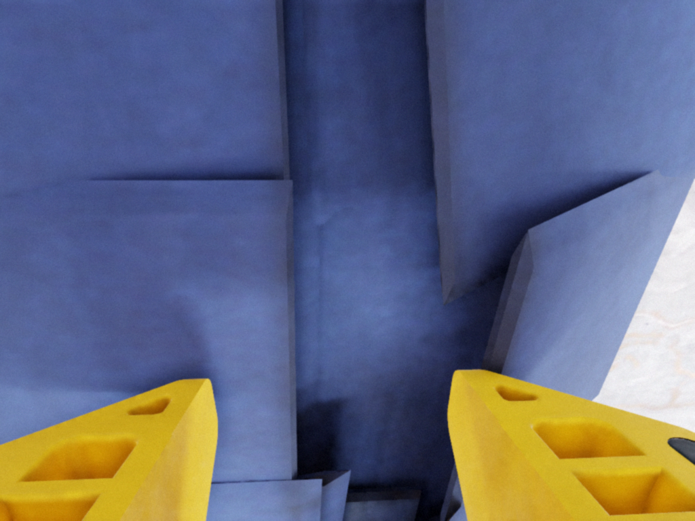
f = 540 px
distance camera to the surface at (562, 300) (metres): 0.100
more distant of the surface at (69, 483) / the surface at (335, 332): surface at (335, 332)
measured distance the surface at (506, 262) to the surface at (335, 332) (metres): 0.042
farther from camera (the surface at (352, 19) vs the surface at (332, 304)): surface at (332, 304)
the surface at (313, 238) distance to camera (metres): 0.108
